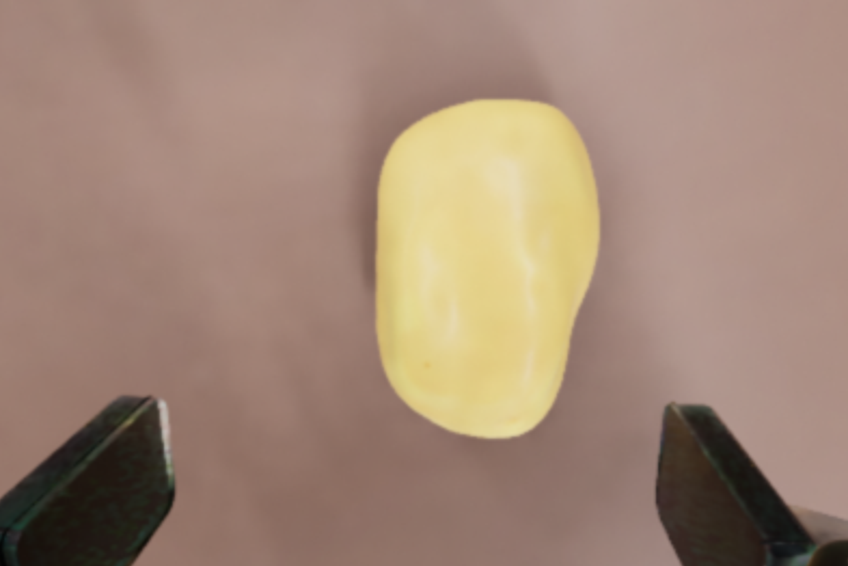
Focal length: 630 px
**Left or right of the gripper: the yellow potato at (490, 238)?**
right

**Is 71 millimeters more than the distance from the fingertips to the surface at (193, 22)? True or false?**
False

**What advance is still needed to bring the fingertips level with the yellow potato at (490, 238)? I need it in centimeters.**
3.5

